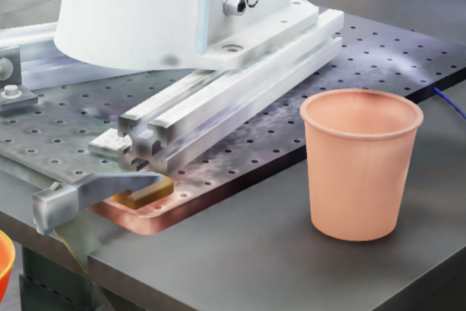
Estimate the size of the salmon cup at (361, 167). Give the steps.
Physical size ≈ 10.3 cm
Endpoints: (361, 89), (361, 240)
Size in the image = 240 - 89 = 151 px
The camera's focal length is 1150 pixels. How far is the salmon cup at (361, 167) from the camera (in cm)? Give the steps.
Distance = focal length × physical size / size in the image = 1150 × 10.3 / 151 = 78.4 cm
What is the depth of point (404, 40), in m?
1.080
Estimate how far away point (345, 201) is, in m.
0.733
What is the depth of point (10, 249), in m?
0.692
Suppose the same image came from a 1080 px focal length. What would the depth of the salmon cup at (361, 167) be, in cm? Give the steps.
Distance = focal length × physical size / size in the image = 1080 × 10.3 / 151 = 73.7 cm
